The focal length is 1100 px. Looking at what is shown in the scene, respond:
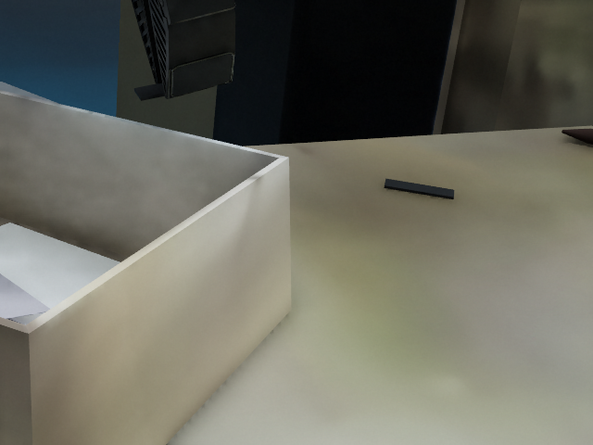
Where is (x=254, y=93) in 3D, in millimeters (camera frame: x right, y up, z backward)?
(-37, 115, -976)

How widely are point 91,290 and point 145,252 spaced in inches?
1.22

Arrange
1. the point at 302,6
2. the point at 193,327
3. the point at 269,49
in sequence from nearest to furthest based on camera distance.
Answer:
the point at 193,327, the point at 302,6, the point at 269,49

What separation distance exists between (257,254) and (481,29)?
1.845m

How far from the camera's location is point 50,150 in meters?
0.480

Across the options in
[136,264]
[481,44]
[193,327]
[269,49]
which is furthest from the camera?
[481,44]

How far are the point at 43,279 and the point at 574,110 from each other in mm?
2012

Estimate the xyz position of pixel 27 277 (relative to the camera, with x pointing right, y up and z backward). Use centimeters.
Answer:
(-11.0, -2.3, -45.0)

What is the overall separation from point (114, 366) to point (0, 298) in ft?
0.342

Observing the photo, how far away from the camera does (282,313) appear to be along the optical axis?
46.4 cm

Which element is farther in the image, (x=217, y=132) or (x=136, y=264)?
(x=217, y=132)

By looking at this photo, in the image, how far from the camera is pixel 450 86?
229.0 cm

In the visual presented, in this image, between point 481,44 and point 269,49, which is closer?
point 269,49

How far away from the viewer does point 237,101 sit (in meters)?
1.016

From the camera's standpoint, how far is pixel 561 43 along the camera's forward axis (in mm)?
2203

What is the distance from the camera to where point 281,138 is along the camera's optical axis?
3.054ft

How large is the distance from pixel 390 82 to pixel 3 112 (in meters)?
0.507

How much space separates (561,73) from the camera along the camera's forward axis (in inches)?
88.39

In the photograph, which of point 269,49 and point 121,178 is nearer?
point 121,178

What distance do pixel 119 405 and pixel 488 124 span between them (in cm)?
193.7

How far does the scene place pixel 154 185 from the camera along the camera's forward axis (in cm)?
46.7

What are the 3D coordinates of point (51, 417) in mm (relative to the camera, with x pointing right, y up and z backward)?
(-69, -55, -309)

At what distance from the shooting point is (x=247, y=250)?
0.417 metres
